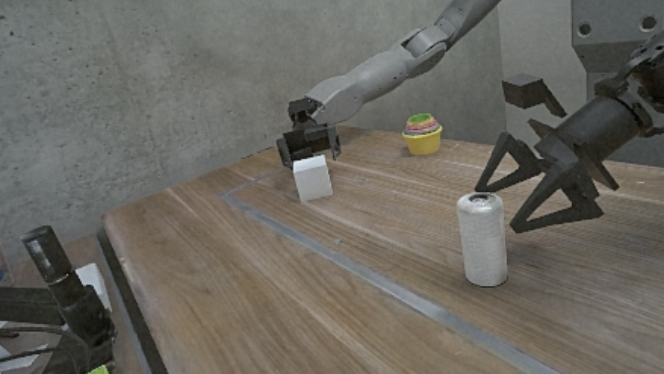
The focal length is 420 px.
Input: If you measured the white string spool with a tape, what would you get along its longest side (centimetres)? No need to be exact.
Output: 11cm.
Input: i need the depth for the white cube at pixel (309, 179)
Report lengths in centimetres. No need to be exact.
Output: 83cm.
